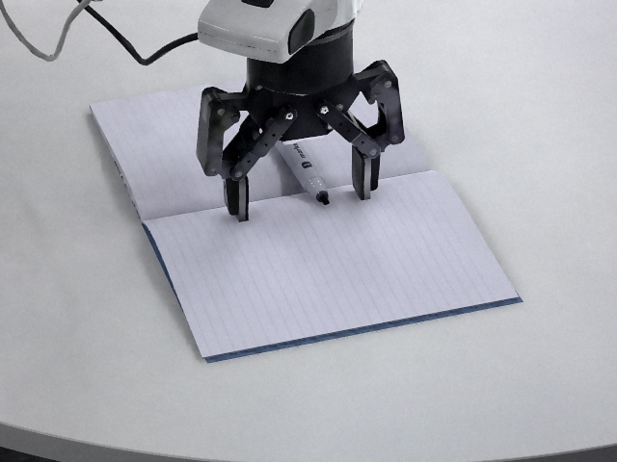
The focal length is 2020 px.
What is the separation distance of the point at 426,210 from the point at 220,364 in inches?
8.61

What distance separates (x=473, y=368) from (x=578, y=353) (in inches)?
2.84

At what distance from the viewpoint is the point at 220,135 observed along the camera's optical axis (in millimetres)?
1400

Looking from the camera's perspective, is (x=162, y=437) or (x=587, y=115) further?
(x=587, y=115)

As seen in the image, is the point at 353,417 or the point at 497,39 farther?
the point at 497,39

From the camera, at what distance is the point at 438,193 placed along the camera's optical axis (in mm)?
1479

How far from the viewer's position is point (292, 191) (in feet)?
4.930

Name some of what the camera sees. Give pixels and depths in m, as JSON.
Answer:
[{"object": "white marker", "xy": [310, 174], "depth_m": 1.482}]

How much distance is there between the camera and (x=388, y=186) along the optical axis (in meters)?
1.491

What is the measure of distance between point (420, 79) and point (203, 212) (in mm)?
269

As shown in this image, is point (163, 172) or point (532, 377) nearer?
point (532, 377)

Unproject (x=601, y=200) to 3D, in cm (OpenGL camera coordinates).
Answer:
(21.7, 2.3, -149.5)

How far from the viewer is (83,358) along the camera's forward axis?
52.79 inches

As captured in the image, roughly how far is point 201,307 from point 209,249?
0.203ft

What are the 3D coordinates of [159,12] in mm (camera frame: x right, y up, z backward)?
(-130, 190, -1758)

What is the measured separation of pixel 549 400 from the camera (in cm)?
129.7

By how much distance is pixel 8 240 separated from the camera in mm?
1461

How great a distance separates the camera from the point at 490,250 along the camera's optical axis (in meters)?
1.428
